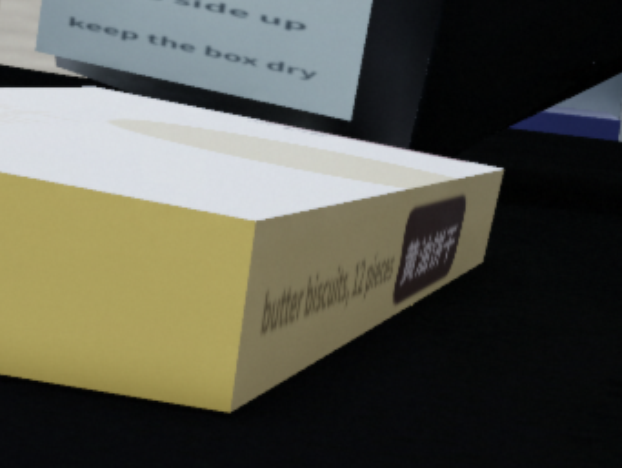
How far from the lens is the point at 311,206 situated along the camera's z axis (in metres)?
0.208

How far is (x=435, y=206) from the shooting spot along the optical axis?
275 mm

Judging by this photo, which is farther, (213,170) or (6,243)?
(213,170)

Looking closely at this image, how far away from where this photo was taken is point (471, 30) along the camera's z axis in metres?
0.450

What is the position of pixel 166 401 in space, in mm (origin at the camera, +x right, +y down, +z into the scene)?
(-14, 16, 188)

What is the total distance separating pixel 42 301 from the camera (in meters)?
0.190

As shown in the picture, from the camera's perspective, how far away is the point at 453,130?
0.454m

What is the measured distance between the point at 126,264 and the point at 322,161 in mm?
89

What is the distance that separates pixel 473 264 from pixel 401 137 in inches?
5.37

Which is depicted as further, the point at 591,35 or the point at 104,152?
the point at 591,35

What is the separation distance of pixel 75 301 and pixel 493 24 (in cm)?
27.2

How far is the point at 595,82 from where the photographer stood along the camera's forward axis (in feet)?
1.706

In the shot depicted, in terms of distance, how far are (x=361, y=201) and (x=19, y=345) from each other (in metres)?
0.051

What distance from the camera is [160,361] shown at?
18.8cm

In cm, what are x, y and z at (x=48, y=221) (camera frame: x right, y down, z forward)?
(-2.5, -0.1, 19.0)

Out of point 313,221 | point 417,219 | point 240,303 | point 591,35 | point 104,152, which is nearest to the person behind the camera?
point 240,303

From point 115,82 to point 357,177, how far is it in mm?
215

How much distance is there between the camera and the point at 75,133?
246mm

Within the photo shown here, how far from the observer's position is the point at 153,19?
0.460m

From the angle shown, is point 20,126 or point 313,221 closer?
point 313,221

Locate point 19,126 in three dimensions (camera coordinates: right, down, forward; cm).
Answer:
(-3.5, -1.3, 24.3)

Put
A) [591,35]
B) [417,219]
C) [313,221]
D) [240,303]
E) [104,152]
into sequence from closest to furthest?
[240,303]
[313,221]
[104,152]
[417,219]
[591,35]

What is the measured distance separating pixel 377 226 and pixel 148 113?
0.074m
